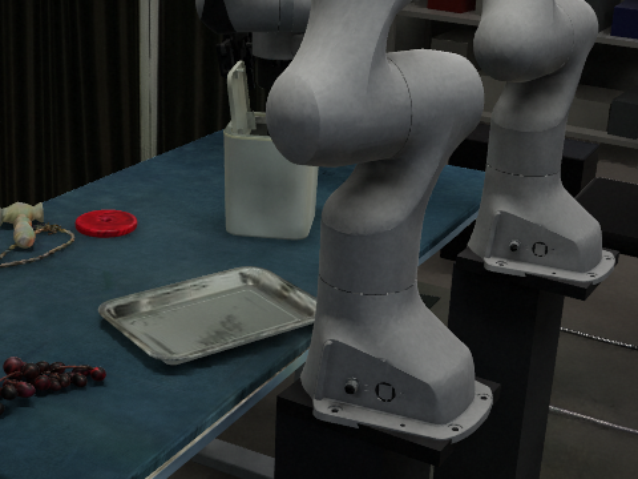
Please determine whether the red disc at pixel (126,224) is closer to the camera than the silver metal tray at pixel (185,317). Format: JSON

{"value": false}

Checking: how far is the point at (192,248) from my camera right now (metres)? No need to be exact. Format: JSON

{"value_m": 1.6}

What's the spatial distance between the cream toy hammer at pixel (17,216) and the white bin at pixel (250,189) (metres)? No need to be exact. Format: JSON

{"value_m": 0.4}

From where this photo was taken, how far away is the cream toy hammer at pixel (17,216) (metres)? No need to be exact. Format: JSON

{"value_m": 1.7}

